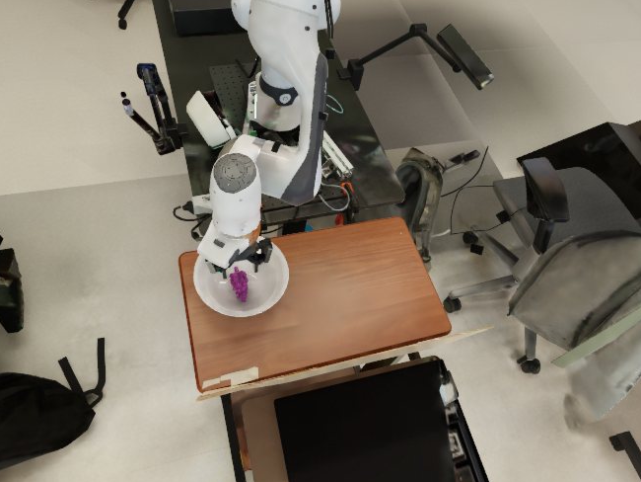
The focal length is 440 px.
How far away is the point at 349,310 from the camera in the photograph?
104.4 cm

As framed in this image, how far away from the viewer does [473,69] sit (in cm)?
110.1

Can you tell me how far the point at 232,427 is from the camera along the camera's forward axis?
1.01 meters

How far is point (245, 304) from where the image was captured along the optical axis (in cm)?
100.7

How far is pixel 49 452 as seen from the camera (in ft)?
4.54

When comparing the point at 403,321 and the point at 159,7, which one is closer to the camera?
the point at 403,321

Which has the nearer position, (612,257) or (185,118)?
(612,257)

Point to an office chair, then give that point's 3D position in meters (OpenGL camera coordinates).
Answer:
(547, 192), at (0.657, 0.141, -1.302)

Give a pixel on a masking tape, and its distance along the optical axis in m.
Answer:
(241, 378), 0.924 m

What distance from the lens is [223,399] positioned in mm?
1039

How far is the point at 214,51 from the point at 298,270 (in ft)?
2.99

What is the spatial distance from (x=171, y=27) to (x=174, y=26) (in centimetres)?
1.2

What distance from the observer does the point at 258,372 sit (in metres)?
0.94

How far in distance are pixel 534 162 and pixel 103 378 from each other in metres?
1.62

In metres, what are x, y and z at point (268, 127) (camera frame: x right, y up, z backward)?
(-0.151, 0.327, -1.294)

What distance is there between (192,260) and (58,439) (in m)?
0.86

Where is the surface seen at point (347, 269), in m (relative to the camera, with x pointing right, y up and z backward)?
(0.067, -0.070, -1.104)

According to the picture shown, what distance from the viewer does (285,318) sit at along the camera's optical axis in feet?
3.32

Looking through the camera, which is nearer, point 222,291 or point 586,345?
point 222,291
